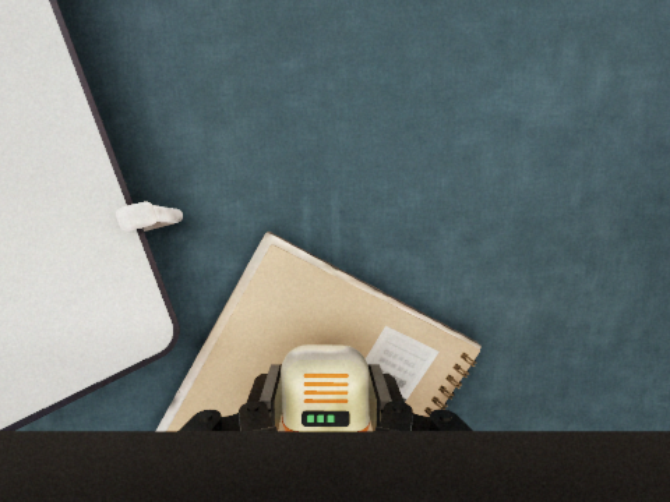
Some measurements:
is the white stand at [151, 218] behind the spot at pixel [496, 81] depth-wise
no
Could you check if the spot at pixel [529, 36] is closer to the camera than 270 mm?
yes
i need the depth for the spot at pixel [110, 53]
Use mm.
201 mm
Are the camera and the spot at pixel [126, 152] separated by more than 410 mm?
no
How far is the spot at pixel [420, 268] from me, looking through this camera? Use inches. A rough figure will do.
9 in
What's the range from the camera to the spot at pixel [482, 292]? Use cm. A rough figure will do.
23 cm
